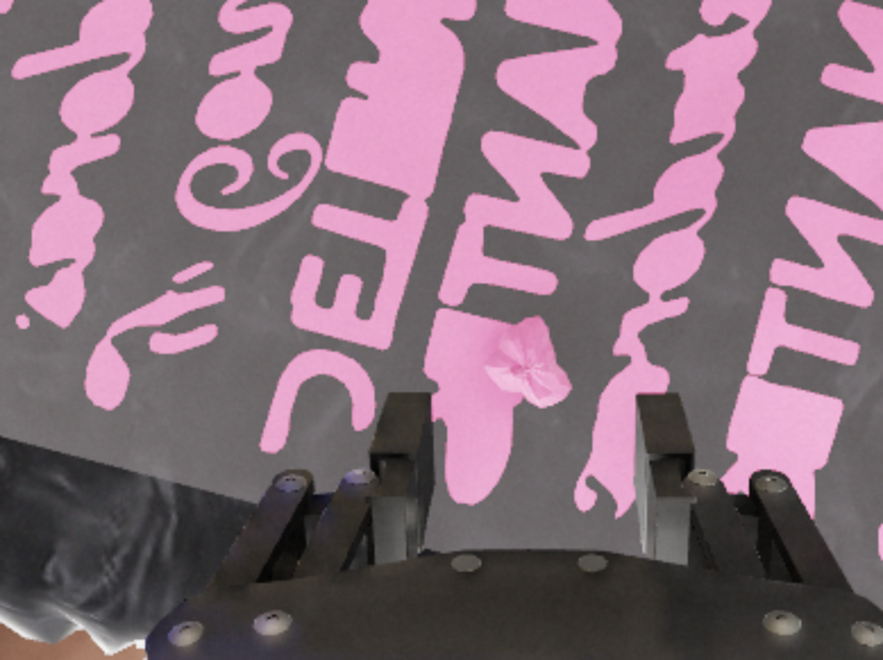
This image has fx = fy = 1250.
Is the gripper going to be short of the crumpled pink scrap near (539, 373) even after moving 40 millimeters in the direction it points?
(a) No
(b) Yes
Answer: a
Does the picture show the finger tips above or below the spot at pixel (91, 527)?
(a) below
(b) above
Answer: b
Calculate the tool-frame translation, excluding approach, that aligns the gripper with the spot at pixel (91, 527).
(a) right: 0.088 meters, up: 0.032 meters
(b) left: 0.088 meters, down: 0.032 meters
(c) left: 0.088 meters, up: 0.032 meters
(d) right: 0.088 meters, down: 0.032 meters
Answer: b
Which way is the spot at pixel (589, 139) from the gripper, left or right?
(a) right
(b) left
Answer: a
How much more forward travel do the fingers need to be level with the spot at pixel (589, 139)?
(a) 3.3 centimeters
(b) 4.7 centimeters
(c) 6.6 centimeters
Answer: b
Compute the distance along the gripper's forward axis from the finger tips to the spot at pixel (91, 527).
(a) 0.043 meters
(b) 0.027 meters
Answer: b
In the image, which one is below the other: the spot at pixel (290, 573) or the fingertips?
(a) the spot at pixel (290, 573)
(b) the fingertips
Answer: a
